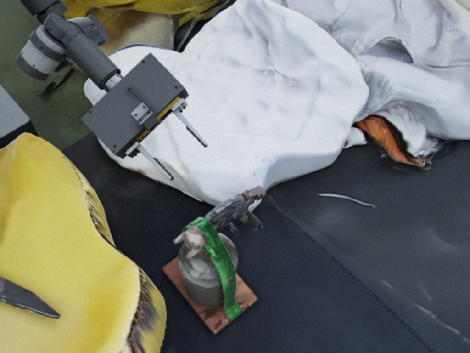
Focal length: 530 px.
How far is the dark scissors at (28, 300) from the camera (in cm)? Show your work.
Real span ≈ 2.9 cm
Opposite edges: (24, 309), (32, 292)
Apparent span = √((32 − 24)² + (309 − 292)²) = 19 px
Depth = focal length × real span / apparent span = 530 × 2.9 / 19 = 80.9 cm
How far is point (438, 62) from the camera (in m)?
1.051
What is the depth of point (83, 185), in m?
0.973
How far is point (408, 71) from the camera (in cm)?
106.5
